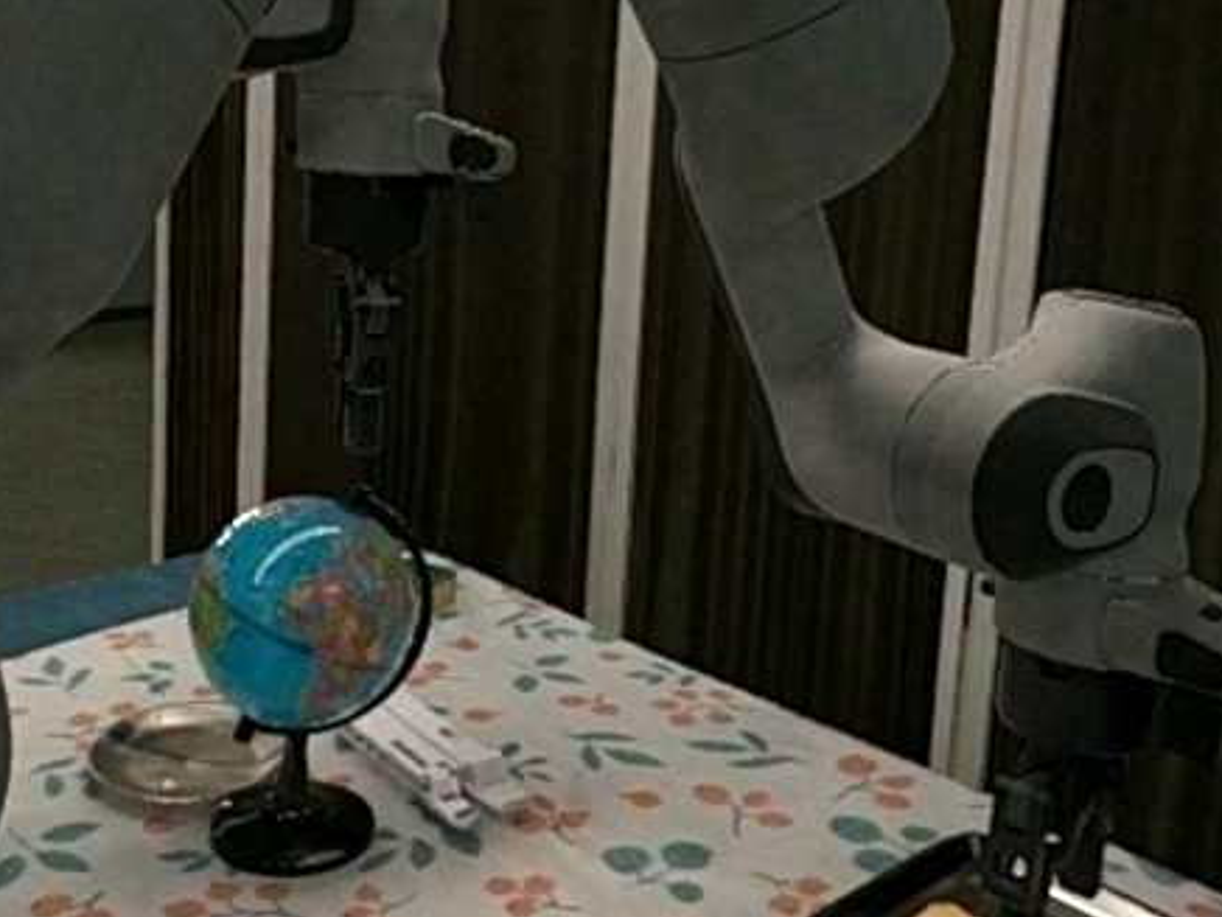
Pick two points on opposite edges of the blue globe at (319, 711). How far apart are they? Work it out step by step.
Actual size ≈ 23.2 cm
Edge pixels: (300, 496), (334, 868)
Size in pixels = sqrt((334 - 300)^2 + (868 - 496)^2) = 374 px
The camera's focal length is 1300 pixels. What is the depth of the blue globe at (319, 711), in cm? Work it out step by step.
Distance from the camera = focal length * actual size / size in pixels = 1300 * 23.2 / 374 = 80.6 cm
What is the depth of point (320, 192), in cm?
77.7
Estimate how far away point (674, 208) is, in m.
1.469
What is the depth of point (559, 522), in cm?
159.9
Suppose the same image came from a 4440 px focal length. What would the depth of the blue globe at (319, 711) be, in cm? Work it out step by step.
Distance from the camera = focal length * actual size / size in pixels = 4440 * 23.2 / 374 = 275.4 cm
